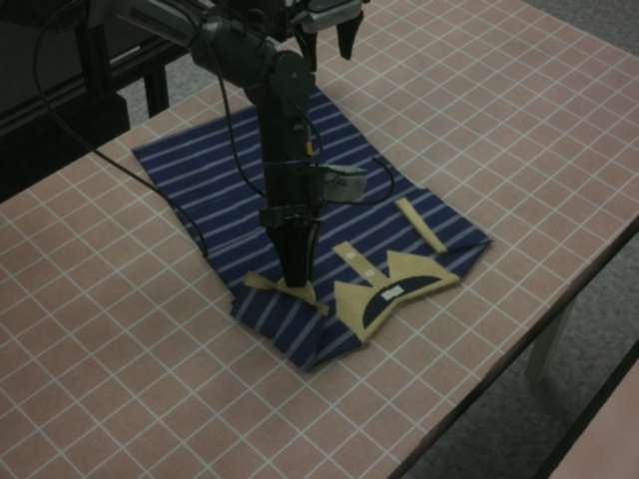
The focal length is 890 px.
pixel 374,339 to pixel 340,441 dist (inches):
5.4
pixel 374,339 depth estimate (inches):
39.5
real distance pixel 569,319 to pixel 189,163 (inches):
44.3
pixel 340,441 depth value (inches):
36.0
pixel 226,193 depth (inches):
45.2
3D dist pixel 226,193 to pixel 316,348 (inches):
10.9
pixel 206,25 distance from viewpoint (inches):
36.6
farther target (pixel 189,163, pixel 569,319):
pixel 569,319
